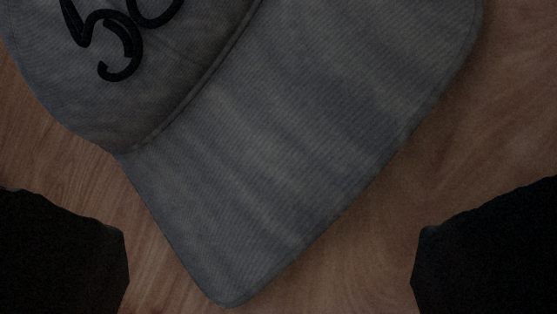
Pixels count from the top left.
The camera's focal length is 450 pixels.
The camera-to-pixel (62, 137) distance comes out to 30 cm.
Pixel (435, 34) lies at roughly 13 cm from the camera.
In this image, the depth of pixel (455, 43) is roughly 13 cm.
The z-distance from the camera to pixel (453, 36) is 13 cm.
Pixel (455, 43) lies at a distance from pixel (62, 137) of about 26 cm.
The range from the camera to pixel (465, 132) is 14 cm.
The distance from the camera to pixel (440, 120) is 15 cm.
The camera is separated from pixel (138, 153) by 20 cm.
